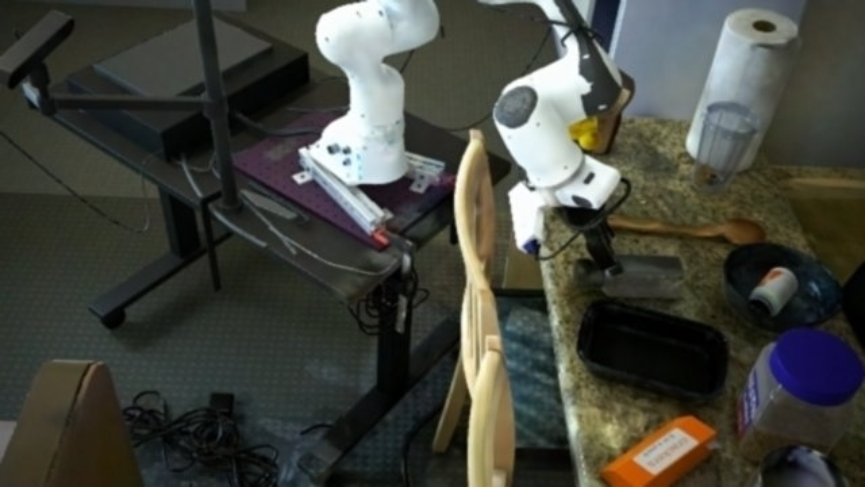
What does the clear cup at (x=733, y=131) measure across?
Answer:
around 0.08 m
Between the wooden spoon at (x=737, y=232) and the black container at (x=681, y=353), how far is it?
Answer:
around 0.33 m
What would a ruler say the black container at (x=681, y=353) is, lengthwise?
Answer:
around 0.23 m
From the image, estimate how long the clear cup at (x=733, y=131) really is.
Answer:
around 0.17 m
